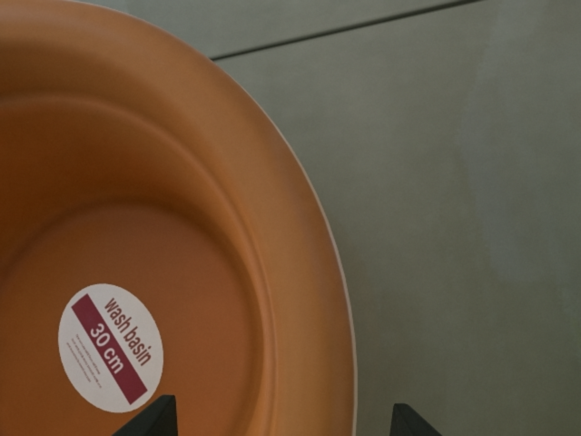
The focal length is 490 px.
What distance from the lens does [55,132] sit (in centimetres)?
24.8

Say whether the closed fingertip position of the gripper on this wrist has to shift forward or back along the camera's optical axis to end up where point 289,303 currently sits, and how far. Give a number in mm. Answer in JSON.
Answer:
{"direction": "forward", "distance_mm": 43}

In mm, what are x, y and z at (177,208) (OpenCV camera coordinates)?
(-67, -6, 289)

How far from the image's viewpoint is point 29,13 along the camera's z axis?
7.69 inches

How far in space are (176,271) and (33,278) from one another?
96 millimetres

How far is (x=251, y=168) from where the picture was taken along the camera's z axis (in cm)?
16.3

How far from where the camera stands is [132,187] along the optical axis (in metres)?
0.293

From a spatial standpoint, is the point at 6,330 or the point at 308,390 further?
the point at 6,330

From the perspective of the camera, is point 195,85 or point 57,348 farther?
point 57,348

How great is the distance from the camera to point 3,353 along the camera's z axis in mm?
299

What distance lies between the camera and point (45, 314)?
0.296 metres

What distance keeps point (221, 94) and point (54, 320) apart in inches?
7.91

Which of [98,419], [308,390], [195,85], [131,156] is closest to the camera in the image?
[308,390]

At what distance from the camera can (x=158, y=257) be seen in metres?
0.288

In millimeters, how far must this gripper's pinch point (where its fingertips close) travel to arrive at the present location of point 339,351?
42

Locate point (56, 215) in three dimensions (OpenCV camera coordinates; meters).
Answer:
(-0.147, -0.001, 0.306)

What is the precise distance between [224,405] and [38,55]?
0.631 feet

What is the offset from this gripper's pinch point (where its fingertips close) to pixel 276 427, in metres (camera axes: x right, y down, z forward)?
(-0.003, 0.019, 0.041)

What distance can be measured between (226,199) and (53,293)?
0.166 meters

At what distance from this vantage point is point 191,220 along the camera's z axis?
0.942ft

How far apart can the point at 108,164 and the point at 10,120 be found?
0.052 m

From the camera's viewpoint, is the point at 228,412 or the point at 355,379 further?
the point at 228,412

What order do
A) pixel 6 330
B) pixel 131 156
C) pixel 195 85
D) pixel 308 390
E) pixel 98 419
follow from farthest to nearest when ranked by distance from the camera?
pixel 6 330 → pixel 98 419 → pixel 131 156 → pixel 195 85 → pixel 308 390

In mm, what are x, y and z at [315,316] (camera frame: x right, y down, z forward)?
(8, 30, 150)

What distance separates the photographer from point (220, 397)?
26.6 cm

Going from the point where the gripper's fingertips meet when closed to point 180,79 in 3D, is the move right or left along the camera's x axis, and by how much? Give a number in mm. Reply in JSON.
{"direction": "left", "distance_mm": 38}
